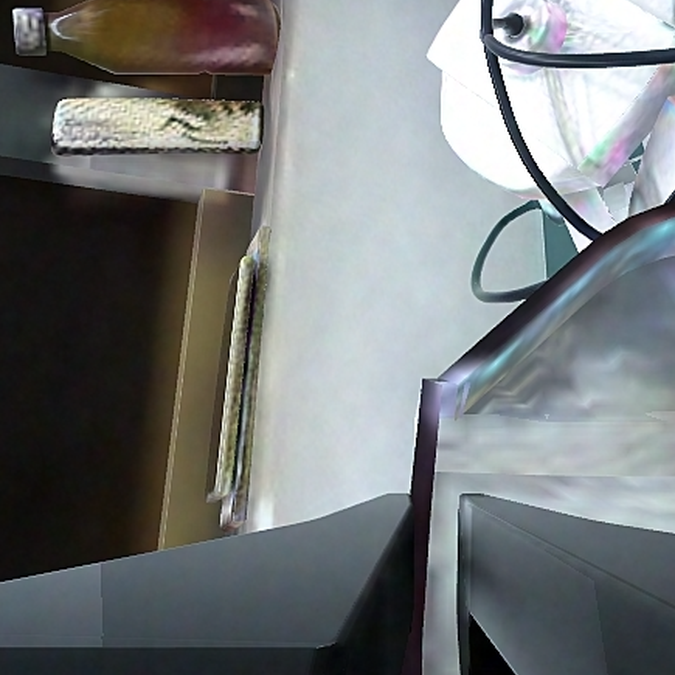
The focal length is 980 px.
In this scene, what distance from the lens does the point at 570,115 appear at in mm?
354

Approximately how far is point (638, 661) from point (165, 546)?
608mm

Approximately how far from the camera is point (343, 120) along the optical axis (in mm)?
656

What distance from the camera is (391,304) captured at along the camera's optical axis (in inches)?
24.33

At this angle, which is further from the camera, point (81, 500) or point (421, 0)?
point (421, 0)

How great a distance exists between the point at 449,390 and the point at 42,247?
632 millimetres

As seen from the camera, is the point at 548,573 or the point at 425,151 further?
the point at 425,151

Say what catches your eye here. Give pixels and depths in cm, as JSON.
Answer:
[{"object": "cream packet", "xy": [112, 135], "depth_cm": 66.5}, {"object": "bottle", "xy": [218, 42], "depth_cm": 68.2}, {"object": "thin rectangular slab", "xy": [227, 427], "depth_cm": 56.5}]

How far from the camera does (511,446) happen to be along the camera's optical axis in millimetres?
110

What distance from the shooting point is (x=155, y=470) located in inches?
26.00

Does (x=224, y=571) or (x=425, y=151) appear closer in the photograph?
(x=224, y=571)

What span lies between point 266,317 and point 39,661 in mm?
568

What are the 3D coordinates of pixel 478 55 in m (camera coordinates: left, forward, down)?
(-0.057, 0.392, -0.115)

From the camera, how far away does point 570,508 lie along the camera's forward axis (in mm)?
114

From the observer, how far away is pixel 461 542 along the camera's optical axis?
97mm

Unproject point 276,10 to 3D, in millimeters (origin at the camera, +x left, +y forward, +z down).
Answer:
(44, 700, -235)

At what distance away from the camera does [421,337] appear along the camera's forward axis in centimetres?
61.5

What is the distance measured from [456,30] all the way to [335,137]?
249mm
